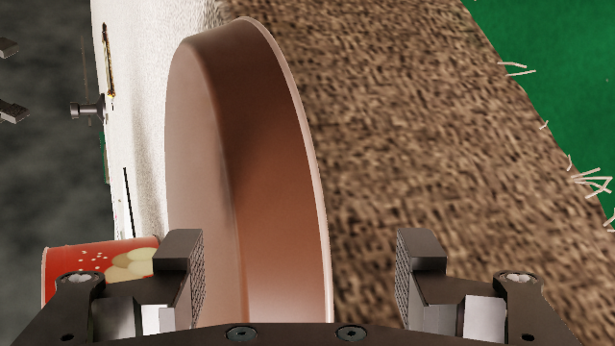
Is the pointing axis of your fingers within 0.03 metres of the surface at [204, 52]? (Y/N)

N.

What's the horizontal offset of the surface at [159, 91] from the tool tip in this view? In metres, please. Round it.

left: 0.11

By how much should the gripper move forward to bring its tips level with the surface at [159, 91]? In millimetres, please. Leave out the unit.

320

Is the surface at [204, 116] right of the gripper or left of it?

left

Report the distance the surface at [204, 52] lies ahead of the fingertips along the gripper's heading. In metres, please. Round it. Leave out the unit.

0.05

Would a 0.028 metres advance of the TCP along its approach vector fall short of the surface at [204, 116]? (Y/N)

Y.

